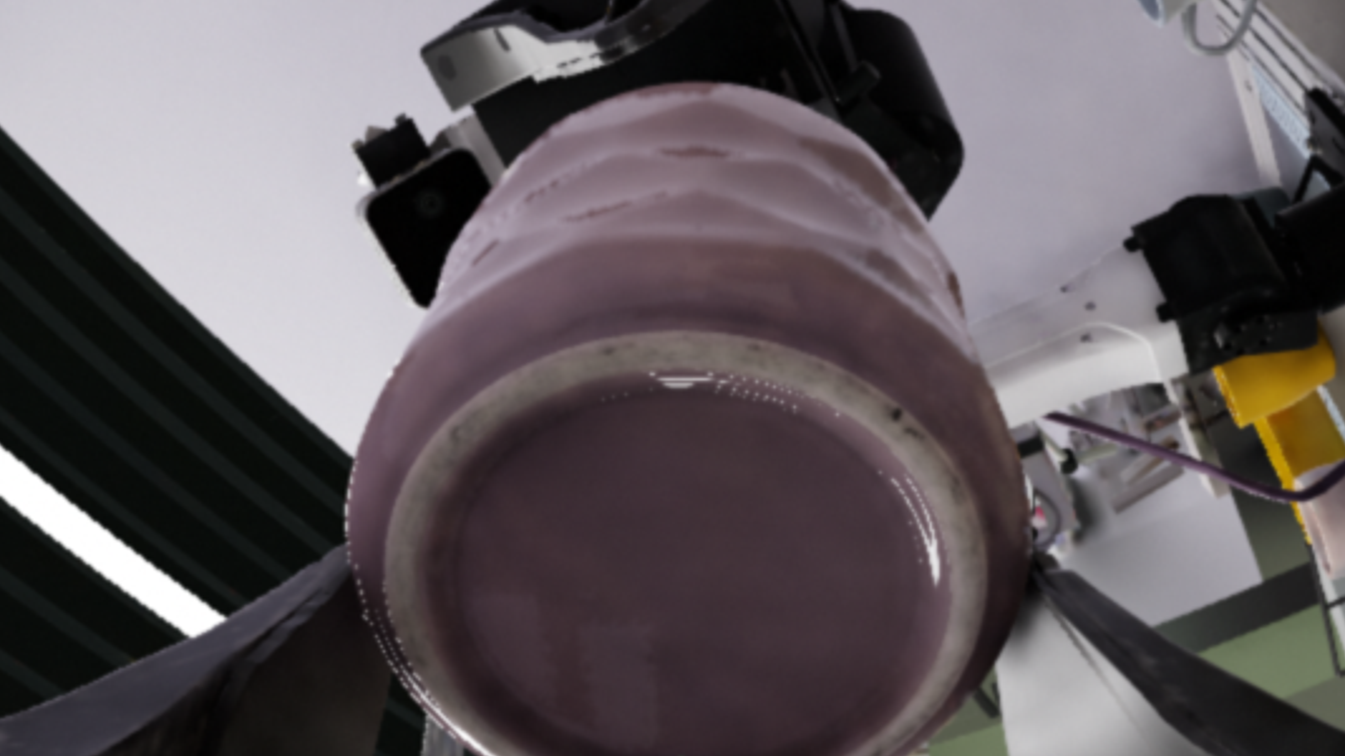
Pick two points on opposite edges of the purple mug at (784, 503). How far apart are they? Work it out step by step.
True size: about 7.5 cm
Edges: (420, 324), (1015, 617)
Apparent size = sqrt((1015 - 420)^2 + (617 - 324)^2) = 663 px
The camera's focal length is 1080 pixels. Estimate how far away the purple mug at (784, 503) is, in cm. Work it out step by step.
Distance = focal length * true size / apparent size = 1080 * 7.5 / 663 = 12.2 cm
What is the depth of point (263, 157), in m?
0.84
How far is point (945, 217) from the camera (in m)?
0.91
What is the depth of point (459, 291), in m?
0.12
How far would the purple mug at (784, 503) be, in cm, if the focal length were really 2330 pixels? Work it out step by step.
Distance = focal length * true size / apparent size = 2330 * 7.5 / 663 = 26.4 cm
